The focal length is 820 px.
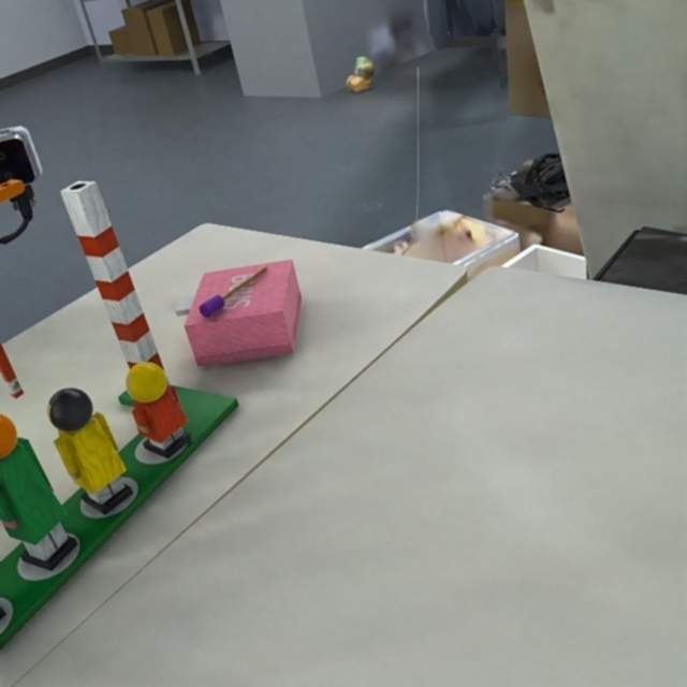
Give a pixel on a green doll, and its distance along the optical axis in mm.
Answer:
(32, 506), 544 mm

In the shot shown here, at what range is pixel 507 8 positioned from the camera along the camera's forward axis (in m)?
1.54

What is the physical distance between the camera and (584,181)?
130.3 cm

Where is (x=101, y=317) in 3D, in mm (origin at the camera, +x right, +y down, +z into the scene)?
(-264, -29, 899)

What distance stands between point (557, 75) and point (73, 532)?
3.054 feet

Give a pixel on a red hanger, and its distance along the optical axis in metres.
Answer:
(5, 373), 0.688 metres

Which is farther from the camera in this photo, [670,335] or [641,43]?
[641,43]

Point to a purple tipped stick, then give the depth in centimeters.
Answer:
(209, 307), 74.3 centimeters

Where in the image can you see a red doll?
(164,425)

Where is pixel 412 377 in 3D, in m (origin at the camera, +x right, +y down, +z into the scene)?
(0.058, 0.028, 0.692)

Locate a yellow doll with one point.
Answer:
(90, 433)

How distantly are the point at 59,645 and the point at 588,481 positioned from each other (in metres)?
0.36

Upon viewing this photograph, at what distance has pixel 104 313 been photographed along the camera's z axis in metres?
0.90

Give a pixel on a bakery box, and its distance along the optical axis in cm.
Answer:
(269,302), 75.5 cm

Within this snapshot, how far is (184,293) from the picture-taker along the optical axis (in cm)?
91.0

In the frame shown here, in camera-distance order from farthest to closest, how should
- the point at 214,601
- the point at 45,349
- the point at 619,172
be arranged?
the point at 619,172, the point at 45,349, the point at 214,601

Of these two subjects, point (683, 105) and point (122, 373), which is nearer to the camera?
point (122, 373)

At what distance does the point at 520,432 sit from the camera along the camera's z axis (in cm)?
60.7

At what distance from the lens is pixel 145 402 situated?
0.62m

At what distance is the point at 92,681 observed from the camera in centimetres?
49.1

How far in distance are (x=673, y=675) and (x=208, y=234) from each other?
76.7 cm

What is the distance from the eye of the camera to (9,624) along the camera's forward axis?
1.743ft

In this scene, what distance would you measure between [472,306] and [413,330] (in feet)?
0.21
